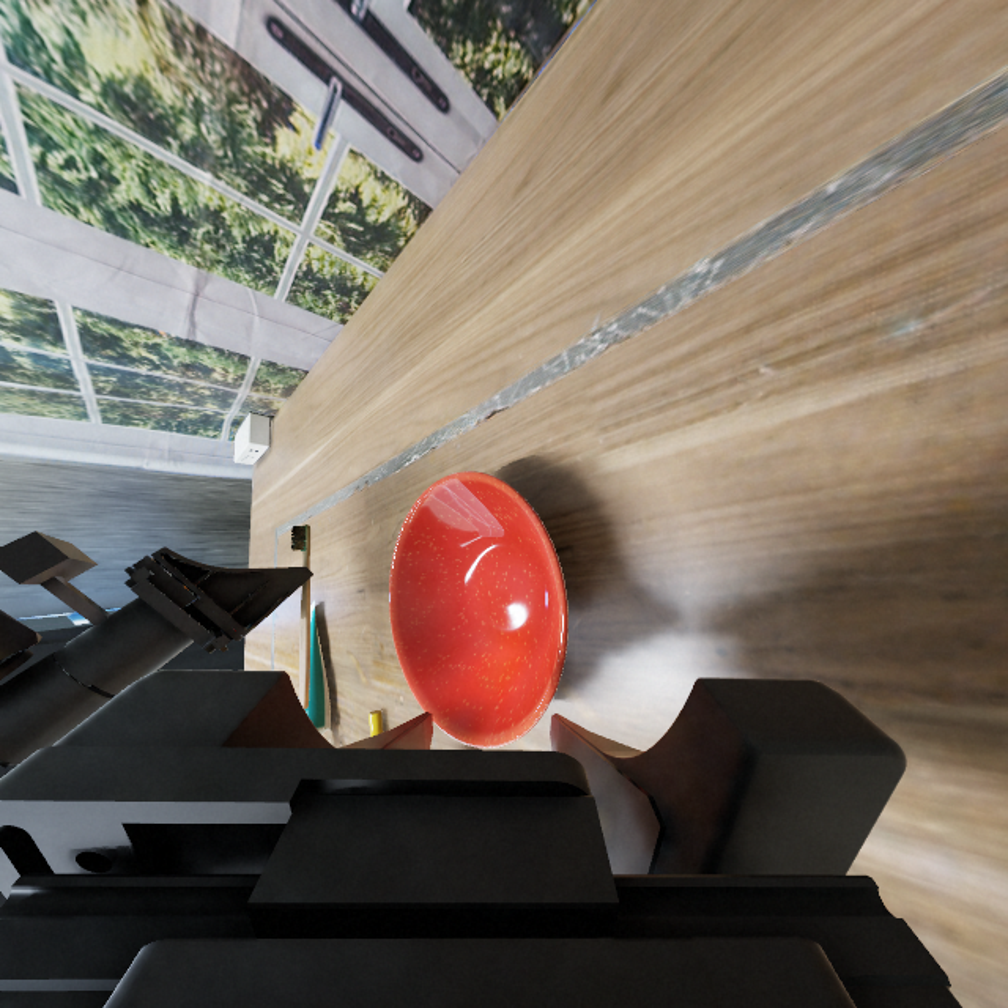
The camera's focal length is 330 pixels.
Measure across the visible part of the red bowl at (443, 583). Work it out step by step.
Actual size ≈ 16.2 cm
Edges: (478, 472), (478, 748)
Size in the image = 748 - 472 = 276 px
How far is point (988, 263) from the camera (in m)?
0.119
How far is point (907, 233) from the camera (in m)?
0.133
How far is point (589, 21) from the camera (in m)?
0.247
